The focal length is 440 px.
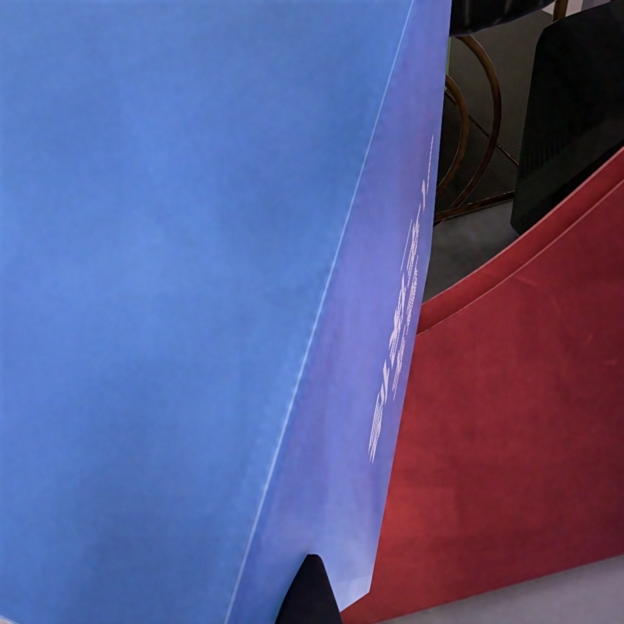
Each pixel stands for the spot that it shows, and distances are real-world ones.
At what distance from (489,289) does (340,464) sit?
1.140ft

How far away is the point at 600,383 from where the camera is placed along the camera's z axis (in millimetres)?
427

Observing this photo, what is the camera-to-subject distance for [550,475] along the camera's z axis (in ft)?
1.449

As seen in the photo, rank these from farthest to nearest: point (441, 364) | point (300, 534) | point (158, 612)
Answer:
point (441, 364) > point (300, 534) > point (158, 612)

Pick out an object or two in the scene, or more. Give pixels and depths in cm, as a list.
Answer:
- brown wire plant stand [471, 43]: 65.9 cm

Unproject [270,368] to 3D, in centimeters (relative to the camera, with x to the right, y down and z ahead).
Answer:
(-0.7, 1.0, 7.4)

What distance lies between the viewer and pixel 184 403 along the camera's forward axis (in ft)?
0.242

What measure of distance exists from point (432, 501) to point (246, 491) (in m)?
0.421

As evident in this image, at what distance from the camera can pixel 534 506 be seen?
45.1 cm

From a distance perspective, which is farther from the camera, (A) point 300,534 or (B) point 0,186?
(B) point 0,186

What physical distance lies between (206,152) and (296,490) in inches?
3.13

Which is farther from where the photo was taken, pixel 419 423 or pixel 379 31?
pixel 419 423

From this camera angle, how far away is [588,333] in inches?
16.49

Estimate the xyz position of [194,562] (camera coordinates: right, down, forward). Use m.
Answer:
(-0.016, 0.035, 0.061)

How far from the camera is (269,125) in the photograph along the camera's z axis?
4.22 inches

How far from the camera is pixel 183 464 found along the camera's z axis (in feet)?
0.225

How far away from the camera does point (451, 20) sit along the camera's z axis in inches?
16.57

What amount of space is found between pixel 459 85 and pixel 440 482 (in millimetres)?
1272
